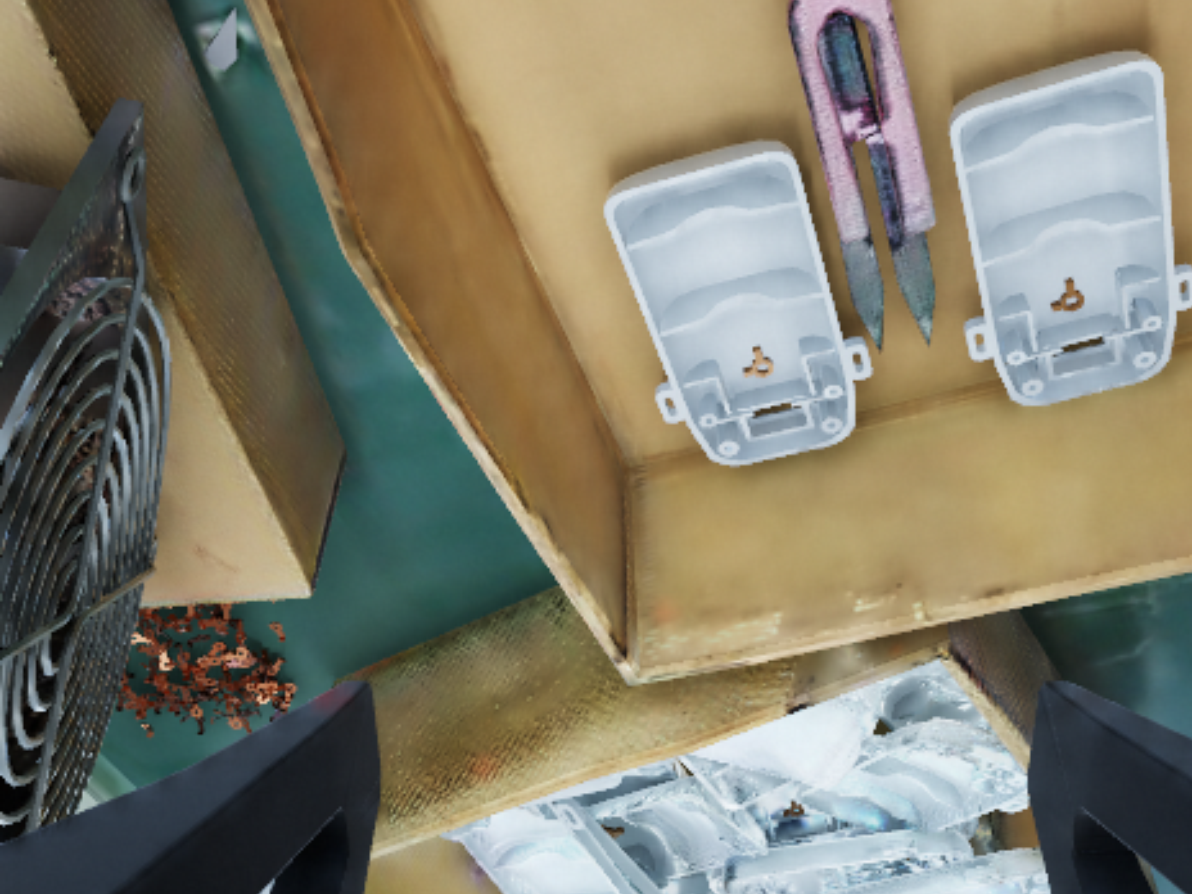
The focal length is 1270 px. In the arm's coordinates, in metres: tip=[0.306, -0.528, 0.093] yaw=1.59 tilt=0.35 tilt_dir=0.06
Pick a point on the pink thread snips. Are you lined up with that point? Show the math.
Pink thread snips: pixel (833, 78)
Where the gripper would land: (670, 24)
Error right in the image ≈ 0.034 m
Error up in the image ≈ -0.011 m
Image right, in the arm's axes = (cos(yaw), sin(yaw)) = (cos(1.59), sin(1.59)) = (-0.019, 1.000)
Image up, in the arm's axes = (-sin(yaw), cos(yaw)) = (-1.000, -0.019)
Move = error right × image right + error up × image up = 0.034 × (-0.019, 1.000) + (-0.011) × (-1.000, -0.019) = (0.010, 0.034) m
Target = tip + move = (0.306, -0.528) + (0.010, 0.034) = (0.316, -0.494) m
Length of the move = √(0.010² + 0.034²) = 0.035 m
Lined up (within 0.02 m)? 0.035 ≥ 0.02, so no
